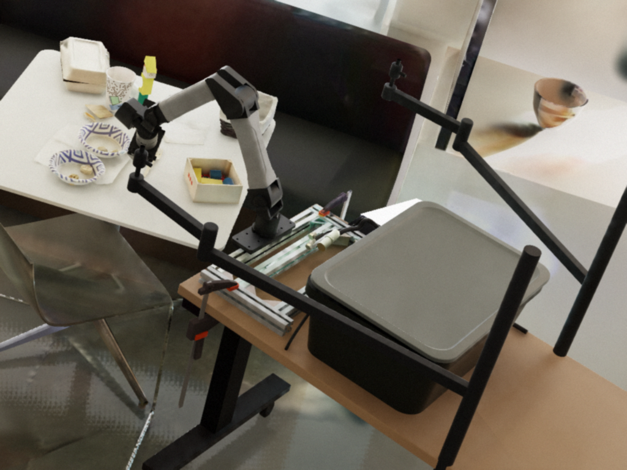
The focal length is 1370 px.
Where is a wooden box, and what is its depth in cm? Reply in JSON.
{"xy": [202, 194], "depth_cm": 376.9}
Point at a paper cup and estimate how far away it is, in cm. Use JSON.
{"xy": [120, 75], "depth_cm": 406.0}
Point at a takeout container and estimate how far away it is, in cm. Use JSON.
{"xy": [79, 72], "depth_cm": 405.2}
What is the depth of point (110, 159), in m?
3.847
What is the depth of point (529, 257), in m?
2.786
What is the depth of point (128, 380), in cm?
415.6
